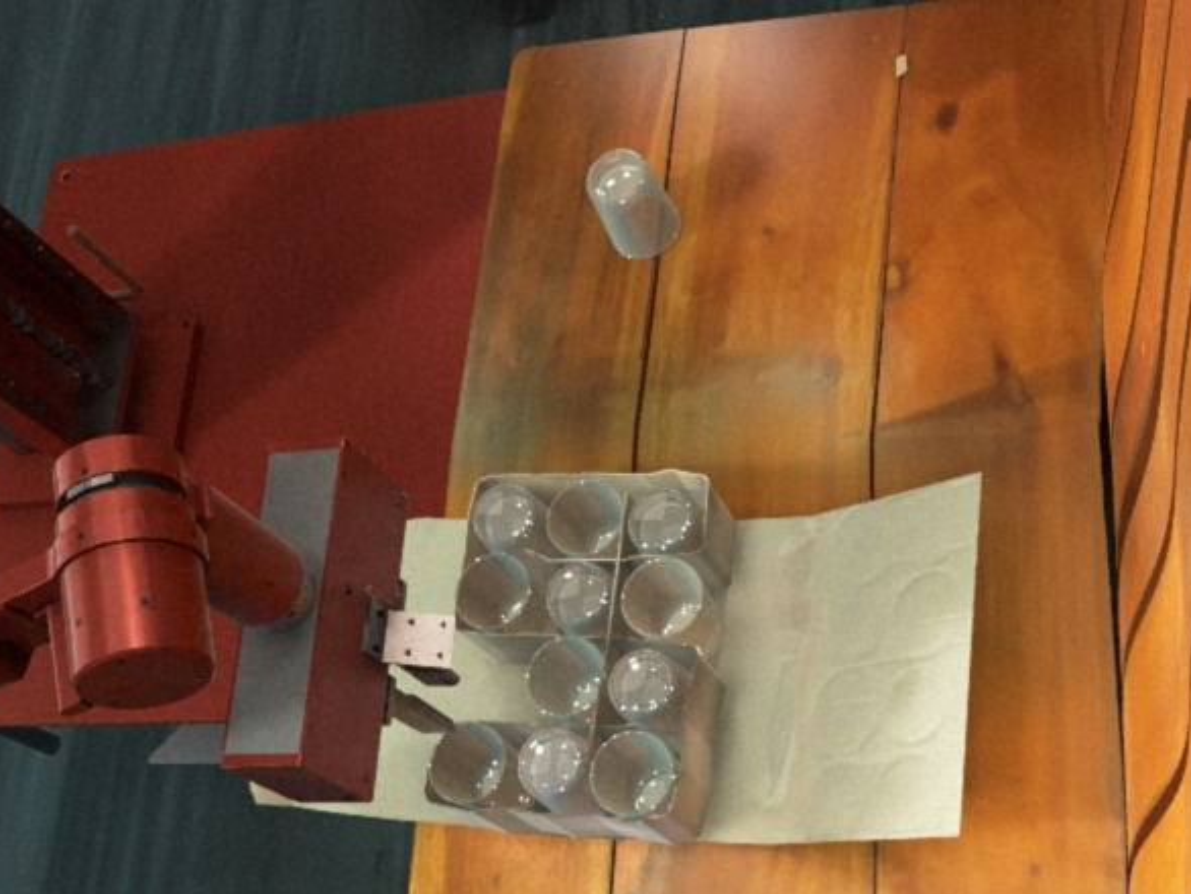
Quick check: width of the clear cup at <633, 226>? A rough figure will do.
2 inches

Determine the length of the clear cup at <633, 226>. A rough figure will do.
3 inches

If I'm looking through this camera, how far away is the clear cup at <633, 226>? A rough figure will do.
43 inches

